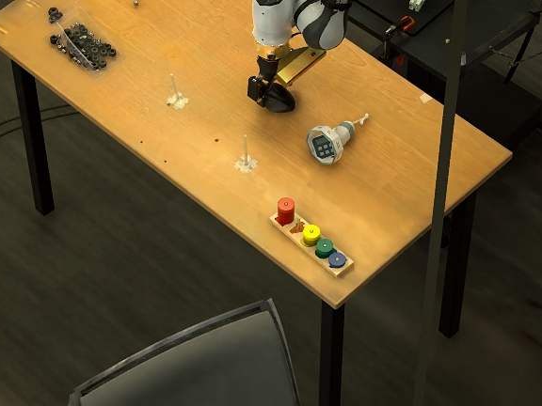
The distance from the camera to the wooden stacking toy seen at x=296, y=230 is 4.17 metres.
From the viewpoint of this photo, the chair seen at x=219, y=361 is 3.71 metres away.
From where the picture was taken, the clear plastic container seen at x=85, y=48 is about 4.46 metres away.
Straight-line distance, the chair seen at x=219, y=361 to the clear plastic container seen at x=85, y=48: 1.07 metres.
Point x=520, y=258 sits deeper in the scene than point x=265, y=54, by 0.81 metres.
